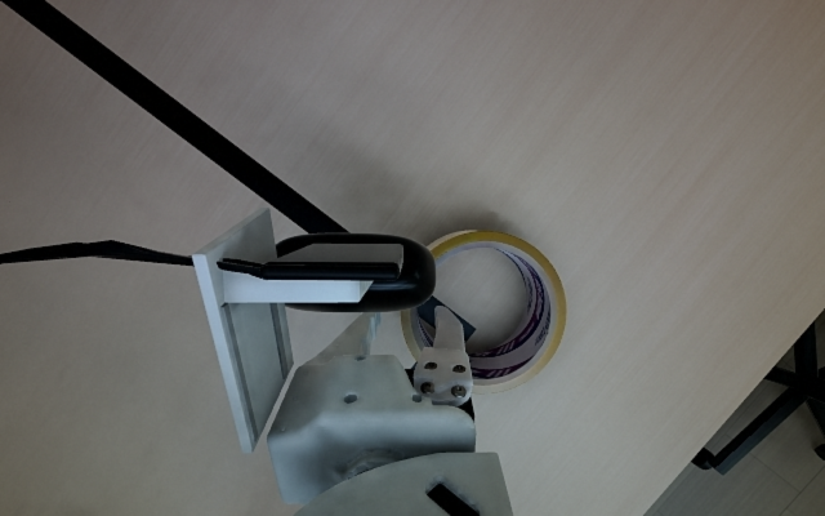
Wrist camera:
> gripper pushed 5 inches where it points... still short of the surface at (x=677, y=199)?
No.
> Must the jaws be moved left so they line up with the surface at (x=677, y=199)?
No.
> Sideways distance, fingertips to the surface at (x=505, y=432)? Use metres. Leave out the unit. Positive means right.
+0.069
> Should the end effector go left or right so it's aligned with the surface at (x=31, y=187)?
left
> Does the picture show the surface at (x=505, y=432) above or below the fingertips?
Below.
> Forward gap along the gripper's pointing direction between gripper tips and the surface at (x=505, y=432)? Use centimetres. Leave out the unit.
1.0
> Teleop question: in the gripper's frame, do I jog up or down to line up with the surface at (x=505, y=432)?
down
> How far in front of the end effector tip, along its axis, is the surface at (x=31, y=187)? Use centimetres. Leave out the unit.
6.2
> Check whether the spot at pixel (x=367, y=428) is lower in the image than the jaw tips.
Yes.
